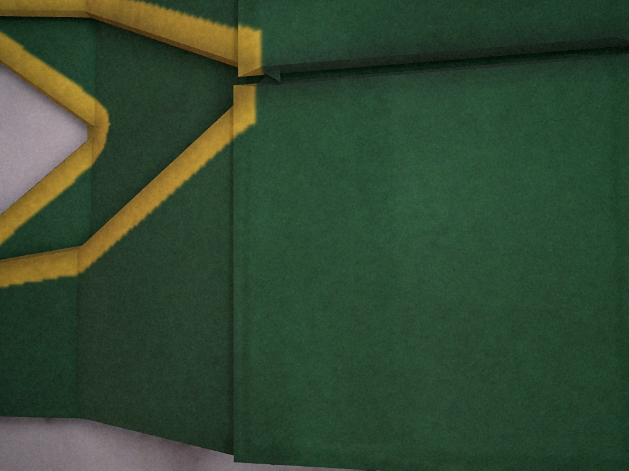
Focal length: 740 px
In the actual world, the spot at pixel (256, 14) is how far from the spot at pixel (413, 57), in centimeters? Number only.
3.5
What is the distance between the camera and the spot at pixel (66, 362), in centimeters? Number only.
20.5
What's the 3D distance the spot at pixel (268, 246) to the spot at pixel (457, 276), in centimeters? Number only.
4.0
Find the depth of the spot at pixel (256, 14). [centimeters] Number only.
15.8
